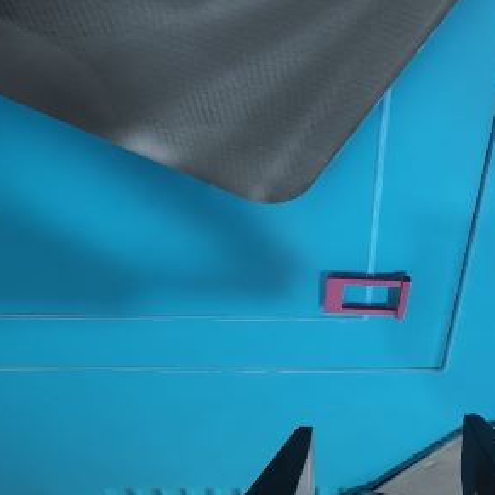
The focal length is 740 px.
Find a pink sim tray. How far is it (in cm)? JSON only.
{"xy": [334, 296], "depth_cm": 16.7}
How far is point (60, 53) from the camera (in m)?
0.115
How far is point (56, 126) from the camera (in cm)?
13.6
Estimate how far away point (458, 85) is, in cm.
13.3
